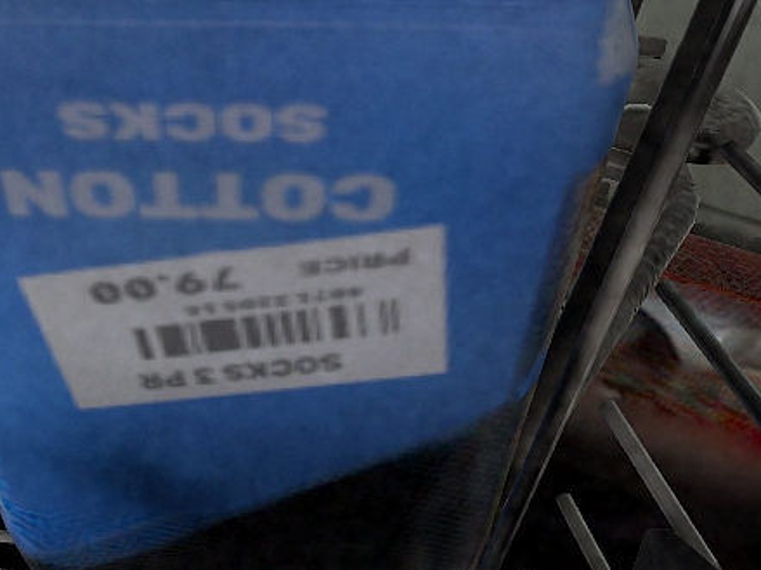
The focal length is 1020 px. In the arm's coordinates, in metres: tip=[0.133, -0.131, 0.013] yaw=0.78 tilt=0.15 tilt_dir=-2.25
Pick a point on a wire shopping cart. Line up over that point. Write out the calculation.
Wire shopping cart: pixel (687, 103)
Spot straight below the gripper: (285, 423)
Gap right in the picture: about 0.053 m
Gap up in the picture: about 0.045 m
Picture right, in the arm's axes = (cos(yaw), sin(yaw)) = (cos(0.78), sin(0.78)) = (0.711, 0.703)
Picture up, in the arm's axes = (-sin(yaw), cos(yaw)) = (-0.703, 0.711)
Move = gap right * picture right + gap up * picture up = 0.053 * (0.711, 0.703) + 0.045 * (-0.703, 0.711) = (0.006, 0.069) m
Target = tip + move = (0.133, -0.131) + (0.006, 0.069) = (0.139, -0.062) m
Length of the move = sqrt(0.006^2 + 0.069^2) = 0.069 m
Already lined up (within 0.02 m)? 0.069 >= 0.02, so no
